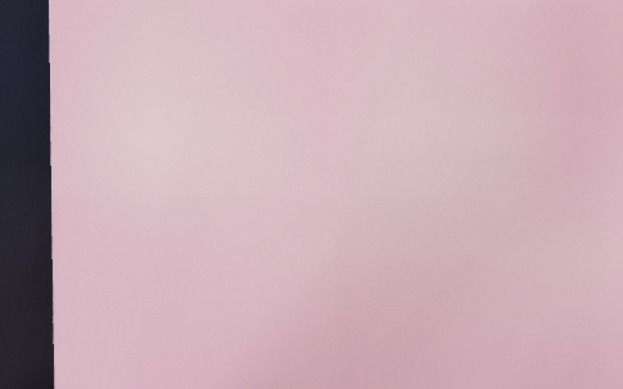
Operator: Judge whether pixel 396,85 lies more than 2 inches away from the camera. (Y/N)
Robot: Y
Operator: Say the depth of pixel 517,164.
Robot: about 4.6 inches
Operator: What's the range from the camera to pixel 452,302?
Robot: about 4.5 inches
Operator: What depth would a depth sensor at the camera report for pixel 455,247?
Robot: about 4.5 inches
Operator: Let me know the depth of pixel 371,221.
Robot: about 4.6 inches
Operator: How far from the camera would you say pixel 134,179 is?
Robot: about 4.6 inches
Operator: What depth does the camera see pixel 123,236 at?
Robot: about 4.6 inches
